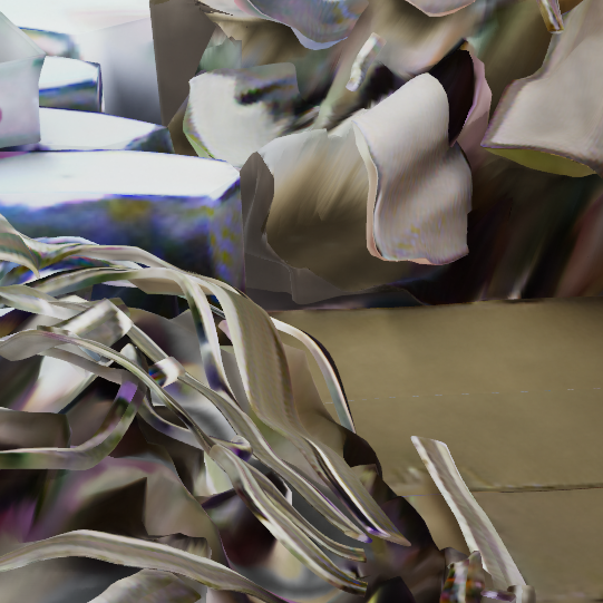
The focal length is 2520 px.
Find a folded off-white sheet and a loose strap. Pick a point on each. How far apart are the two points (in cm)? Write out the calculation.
Folded off-white sheet: pixel (418, 187), depth: about 133.5 cm
Loose strap: pixel (37, 551), depth: about 86.0 cm
Offset in the image plane: about 21.1 cm
Depth offset = 133.5 - 86.0 = 47.5 cm
Straight-line distance = sqrt(offset in the image plane^2 + depth offset^2) = sqrt(21.1^2 + 47.5^2) = 52.0 cm
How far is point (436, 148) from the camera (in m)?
1.348
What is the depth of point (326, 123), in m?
1.384
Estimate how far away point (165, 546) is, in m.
0.901
